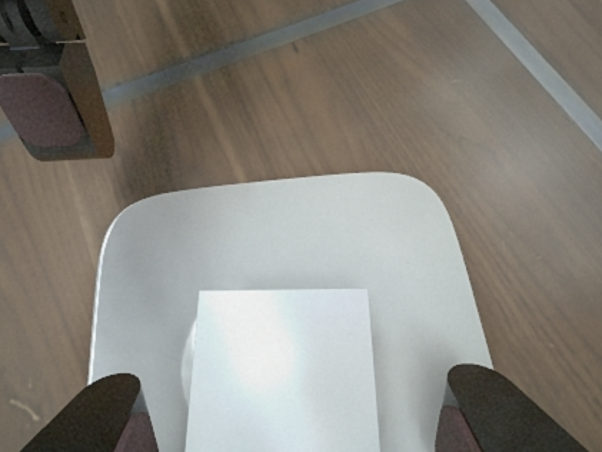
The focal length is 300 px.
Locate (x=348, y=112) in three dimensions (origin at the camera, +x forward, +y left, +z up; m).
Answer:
(0.229, -0.035, 0.084)

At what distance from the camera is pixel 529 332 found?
0.180m

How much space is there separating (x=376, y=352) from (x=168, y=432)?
4.73 inches

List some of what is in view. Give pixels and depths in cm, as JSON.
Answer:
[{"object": "white cube", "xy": [256, 424], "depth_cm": 10.0}]

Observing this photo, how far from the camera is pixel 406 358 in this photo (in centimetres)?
16.7

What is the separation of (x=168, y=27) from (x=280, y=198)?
0.613 feet

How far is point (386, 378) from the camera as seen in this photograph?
165 mm

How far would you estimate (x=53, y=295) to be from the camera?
0.602 feet

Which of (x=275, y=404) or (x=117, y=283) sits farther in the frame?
(x=117, y=283)

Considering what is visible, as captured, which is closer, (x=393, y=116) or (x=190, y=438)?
(x=190, y=438)

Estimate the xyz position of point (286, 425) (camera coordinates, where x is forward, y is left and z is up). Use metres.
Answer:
(0.099, 0.005, -0.068)

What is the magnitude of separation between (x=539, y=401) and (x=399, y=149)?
0.174 metres

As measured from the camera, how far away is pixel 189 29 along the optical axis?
25.4cm

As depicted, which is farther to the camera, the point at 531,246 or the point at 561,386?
the point at 531,246

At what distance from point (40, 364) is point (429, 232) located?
0.791ft

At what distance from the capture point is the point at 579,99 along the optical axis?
0.769 ft

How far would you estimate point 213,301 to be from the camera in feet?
0.373

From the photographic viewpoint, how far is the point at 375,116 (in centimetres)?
22.8
